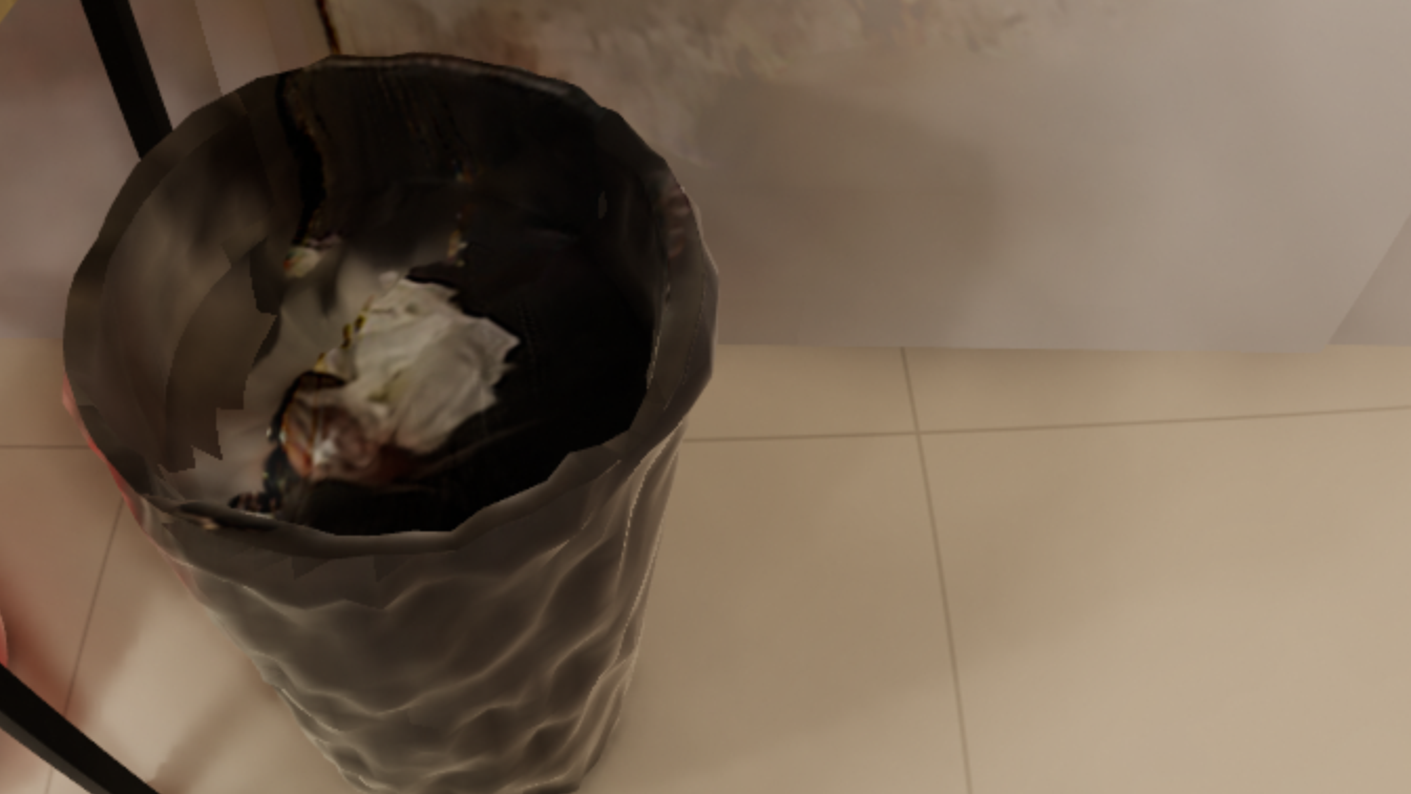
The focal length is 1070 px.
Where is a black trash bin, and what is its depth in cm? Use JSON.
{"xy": [498, 293], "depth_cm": 74.4}
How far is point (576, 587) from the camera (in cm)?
55.5
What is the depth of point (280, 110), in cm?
73.1
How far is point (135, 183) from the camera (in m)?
0.638
